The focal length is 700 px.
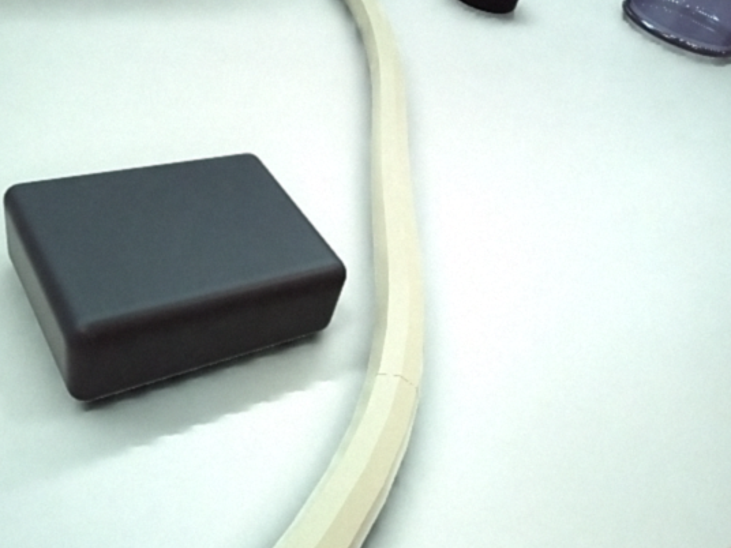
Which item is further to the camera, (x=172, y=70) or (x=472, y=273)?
(x=172, y=70)

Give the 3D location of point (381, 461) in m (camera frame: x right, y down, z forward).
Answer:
(0.002, 0.027, 0.102)

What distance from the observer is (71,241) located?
10.6 centimetres

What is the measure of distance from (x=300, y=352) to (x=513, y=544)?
4.7 cm

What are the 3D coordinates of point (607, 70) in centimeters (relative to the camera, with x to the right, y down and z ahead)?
(9.0, -7.6, 27.1)

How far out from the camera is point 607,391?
141 mm

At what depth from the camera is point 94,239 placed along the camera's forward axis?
10.8 centimetres

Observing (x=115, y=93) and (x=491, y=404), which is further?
(x=115, y=93)

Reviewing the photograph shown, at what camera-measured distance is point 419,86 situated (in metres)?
0.218

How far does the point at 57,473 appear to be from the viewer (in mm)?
97

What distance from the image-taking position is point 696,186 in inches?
8.65

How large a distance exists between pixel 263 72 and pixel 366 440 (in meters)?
0.128

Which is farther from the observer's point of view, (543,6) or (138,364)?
(543,6)

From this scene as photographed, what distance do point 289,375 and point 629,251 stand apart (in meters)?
0.103

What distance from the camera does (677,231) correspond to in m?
0.196

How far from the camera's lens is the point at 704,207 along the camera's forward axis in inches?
8.30

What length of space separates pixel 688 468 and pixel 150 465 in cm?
9.6
